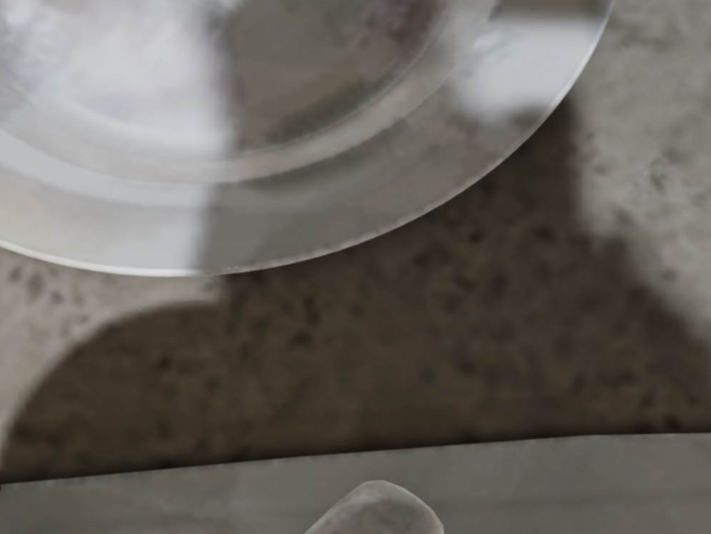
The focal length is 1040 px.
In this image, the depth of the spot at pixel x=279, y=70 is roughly 12 in.
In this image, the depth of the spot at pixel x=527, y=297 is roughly 11 in.
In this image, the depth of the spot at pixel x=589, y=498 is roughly 10 in.
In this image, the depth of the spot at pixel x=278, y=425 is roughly 10 in.
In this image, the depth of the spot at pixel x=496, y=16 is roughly 11 in.
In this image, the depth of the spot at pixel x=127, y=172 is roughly 11 in.
